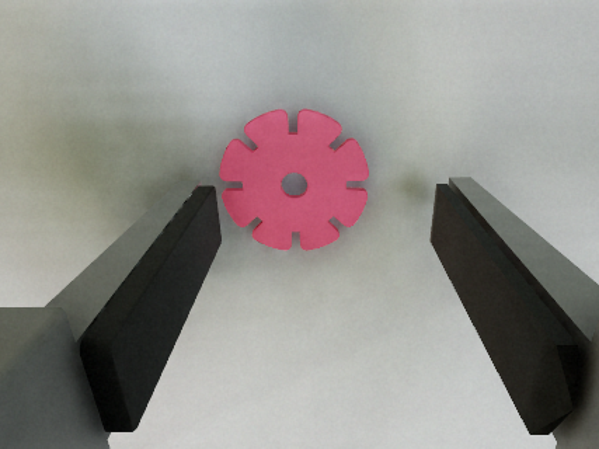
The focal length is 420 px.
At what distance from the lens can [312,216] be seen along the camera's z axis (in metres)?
0.094

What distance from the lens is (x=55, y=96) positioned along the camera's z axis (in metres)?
0.088

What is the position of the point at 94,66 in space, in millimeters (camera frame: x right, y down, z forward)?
(-41, -32, 85)

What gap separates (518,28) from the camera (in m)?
0.079

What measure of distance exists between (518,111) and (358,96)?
0.109 feet

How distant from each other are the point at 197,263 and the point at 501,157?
0.067 meters

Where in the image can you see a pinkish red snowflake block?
(274, 209)

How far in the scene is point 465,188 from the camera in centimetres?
7.3

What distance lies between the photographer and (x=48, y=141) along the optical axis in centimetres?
9.2

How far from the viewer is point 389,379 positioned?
118 mm

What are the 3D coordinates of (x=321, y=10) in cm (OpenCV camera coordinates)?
(0.4, -4.0, 7.9)

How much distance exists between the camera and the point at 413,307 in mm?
107

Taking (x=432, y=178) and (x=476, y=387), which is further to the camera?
(x=476, y=387)

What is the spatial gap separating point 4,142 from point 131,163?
2.7cm

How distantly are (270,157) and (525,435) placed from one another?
114mm

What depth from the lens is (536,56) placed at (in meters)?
0.081

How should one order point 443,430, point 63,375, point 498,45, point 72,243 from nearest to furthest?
point 63,375 → point 498,45 → point 72,243 → point 443,430

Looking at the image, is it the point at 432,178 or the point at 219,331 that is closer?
the point at 432,178
